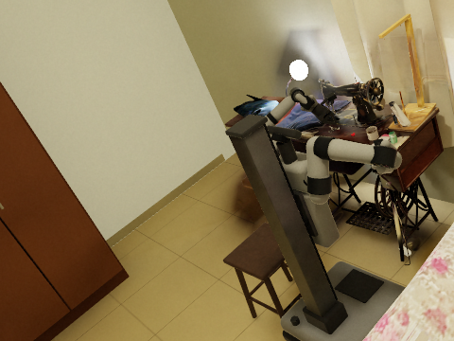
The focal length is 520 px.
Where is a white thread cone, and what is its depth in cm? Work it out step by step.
Pixel: (406, 123)
Edges: (392, 101), (407, 126)
Apparent size = sqrt((407 - 392)**2 + (126 - 101)**2) = 29 px
Real size ~ 14.2 cm
Distance = focal length * real size / apparent size = 520 * 14.2 / 29 = 254.6 cm
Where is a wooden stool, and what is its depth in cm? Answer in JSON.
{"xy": [265, 247], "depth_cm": 261.0}
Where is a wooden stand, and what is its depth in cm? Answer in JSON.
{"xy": [418, 109], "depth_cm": 254.6}
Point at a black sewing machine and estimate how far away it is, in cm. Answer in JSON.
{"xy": [368, 98], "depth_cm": 249.2}
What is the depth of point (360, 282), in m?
2.489
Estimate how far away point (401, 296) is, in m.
1.672
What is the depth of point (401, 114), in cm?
241.3
